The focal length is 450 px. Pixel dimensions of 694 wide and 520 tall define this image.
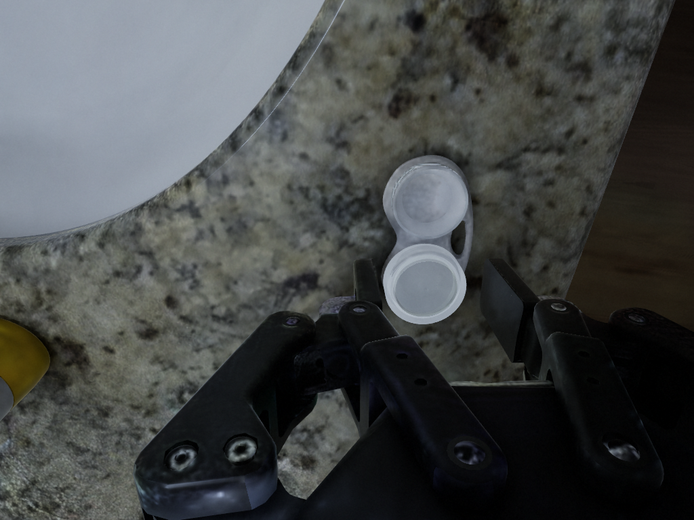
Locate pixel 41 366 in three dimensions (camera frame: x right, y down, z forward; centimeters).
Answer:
(-12.8, 4.5, 18.9)

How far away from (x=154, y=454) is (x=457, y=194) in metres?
0.126

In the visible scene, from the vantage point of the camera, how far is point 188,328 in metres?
0.194

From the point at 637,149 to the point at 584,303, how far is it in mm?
396

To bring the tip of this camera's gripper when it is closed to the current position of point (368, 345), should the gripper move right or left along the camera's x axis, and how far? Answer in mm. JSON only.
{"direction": "left", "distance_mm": 26}

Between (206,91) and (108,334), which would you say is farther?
(206,91)

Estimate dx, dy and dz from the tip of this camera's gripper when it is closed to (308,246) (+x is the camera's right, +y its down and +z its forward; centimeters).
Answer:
(-4.6, -1.2, 0.8)

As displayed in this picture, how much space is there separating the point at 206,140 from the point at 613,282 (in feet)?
3.913

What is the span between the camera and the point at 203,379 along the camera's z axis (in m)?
0.205

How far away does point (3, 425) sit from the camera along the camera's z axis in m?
0.213

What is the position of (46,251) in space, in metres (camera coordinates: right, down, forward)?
(-0.120, -0.003, 0.180)

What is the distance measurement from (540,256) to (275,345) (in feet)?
0.409

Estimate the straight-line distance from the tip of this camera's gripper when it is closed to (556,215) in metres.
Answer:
0.057

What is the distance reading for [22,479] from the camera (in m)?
0.227

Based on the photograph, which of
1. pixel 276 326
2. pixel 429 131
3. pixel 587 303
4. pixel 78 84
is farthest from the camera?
pixel 587 303

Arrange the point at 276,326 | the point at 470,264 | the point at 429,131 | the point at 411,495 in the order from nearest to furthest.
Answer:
the point at 411,495, the point at 276,326, the point at 429,131, the point at 470,264

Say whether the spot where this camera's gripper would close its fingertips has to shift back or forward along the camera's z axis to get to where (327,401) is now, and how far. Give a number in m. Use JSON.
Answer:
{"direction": "forward", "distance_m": 0.039}

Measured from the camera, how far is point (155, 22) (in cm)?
25.5

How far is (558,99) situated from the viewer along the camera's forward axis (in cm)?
16.0

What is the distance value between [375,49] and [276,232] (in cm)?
7.5

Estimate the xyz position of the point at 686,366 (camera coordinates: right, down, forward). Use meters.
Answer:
(0.080, 0.025, 0.106)

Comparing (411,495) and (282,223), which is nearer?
(411,495)

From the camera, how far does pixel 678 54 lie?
0.938 m

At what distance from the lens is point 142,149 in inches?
9.74

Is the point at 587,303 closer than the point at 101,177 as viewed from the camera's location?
No

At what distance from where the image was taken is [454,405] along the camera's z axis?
82 millimetres

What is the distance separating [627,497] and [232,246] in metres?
0.148
